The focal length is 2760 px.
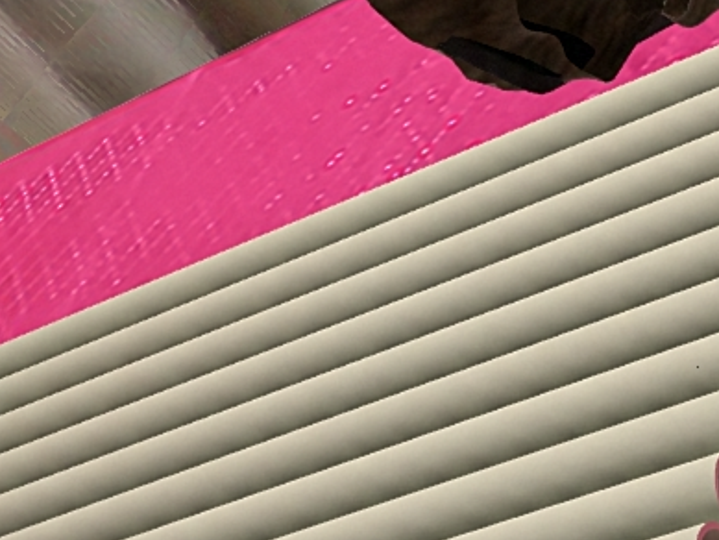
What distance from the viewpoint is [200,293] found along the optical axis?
0.70 metres

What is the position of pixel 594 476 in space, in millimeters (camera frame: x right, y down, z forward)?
(44, 39, 517)

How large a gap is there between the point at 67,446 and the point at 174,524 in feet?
0.25

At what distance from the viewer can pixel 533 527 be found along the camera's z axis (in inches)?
20.12

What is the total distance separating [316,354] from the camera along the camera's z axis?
2.051ft

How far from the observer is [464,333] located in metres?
0.59

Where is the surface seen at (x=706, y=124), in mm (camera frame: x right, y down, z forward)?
(75, -31, 598)

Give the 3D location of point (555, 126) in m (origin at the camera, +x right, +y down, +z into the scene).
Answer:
(0.045, -0.033, 0.638)

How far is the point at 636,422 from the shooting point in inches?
20.36

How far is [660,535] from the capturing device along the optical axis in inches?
19.44

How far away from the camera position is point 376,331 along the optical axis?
2.020 feet

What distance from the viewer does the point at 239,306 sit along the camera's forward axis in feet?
2.21

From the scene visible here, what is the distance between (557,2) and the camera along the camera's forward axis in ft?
0.96

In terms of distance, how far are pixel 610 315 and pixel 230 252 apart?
0.16 m
